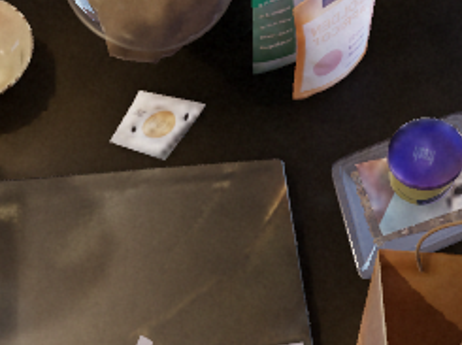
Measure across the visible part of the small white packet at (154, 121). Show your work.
True size ≈ 8.0 cm
Edges: (131, 107), (182, 137)
Size in pixels = √((182 - 131)² + (137 - 107)²) = 59 px
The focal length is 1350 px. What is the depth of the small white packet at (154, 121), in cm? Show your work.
Depth = focal length · true size / size in pixels = 1350 · 8.0 / 59 = 183.1 cm
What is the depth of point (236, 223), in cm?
164.2
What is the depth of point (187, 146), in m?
1.73
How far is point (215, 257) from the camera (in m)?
1.62
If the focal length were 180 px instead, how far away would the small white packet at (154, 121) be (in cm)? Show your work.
Depth = focal length · true size / size in pixels = 180 · 8.0 / 59 = 24.4 cm
